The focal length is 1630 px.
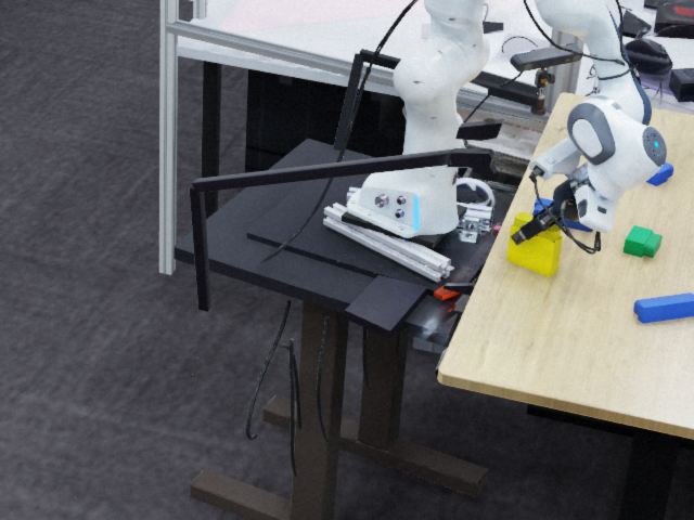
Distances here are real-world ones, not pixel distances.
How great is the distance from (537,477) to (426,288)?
866 millimetres

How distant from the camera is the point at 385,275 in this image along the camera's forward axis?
3.171 metres

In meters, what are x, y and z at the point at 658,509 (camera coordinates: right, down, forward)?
(0.562, 0.450, 2.944)

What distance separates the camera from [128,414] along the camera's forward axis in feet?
12.851

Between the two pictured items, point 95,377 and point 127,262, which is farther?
point 127,262

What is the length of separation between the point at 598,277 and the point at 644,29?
4.939 ft

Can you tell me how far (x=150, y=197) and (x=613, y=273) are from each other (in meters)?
2.063

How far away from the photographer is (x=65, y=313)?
14.027ft

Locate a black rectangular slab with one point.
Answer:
(394, 298)

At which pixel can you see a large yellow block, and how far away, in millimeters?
(528, 258), 3080 millimeters

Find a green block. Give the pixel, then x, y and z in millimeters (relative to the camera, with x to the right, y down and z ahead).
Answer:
(638, 241), at (561, -37, 3146)

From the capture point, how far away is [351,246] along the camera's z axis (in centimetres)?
326.0

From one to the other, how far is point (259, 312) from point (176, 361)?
317 mm

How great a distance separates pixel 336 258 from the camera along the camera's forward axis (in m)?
3.216

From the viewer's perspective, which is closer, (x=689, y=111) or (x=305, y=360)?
(x=305, y=360)

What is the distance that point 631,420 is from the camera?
271.1cm

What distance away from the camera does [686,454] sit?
12.859ft

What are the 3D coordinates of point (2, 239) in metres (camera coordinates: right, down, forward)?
(-0.965, -0.056, 4.576)

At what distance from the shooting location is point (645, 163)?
2824 mm

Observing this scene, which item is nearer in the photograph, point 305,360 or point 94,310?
point 305,360

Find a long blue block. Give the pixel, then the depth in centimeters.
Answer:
(676, 307), 295.6 centimeters
